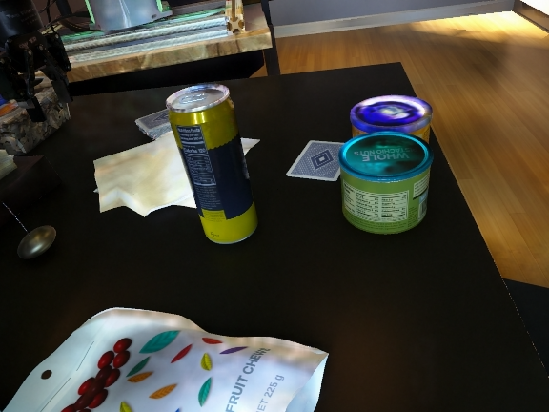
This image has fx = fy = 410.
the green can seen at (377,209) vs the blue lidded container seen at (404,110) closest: the green can
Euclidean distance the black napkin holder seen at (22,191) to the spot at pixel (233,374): 40.9 centimeters
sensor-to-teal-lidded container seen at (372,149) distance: 39.3 centimeters
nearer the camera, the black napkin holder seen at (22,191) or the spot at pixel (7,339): the spot at pixel (7,339)
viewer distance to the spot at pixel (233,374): 25.2 centimeters
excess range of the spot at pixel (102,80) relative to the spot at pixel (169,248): 47.7 centimeters
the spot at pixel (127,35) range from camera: 87.1 centimeters
